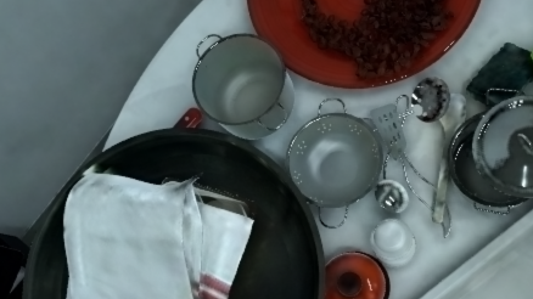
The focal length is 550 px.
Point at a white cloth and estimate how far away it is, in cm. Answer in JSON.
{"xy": [123, 236], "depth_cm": 50.6}
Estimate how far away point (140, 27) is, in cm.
74.3
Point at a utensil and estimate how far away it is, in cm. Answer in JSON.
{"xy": [396, 146], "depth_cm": 56.5}
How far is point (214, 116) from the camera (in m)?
0.585
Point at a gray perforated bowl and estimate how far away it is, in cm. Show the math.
Location: (334, 163)
Endpoints: (297, 132), (368, 193)
Apparent span = sqrt((368 - 297)**2 + (193 - 132)**2) = 94 px
Actual span ~ 9.7 cm
Depth = focal length * actual span / apparent span = 550 * 9.7 / 94 = 56.8 cm
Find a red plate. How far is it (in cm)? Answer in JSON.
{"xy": [267, 11], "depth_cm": 60.5}
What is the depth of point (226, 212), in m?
0.496
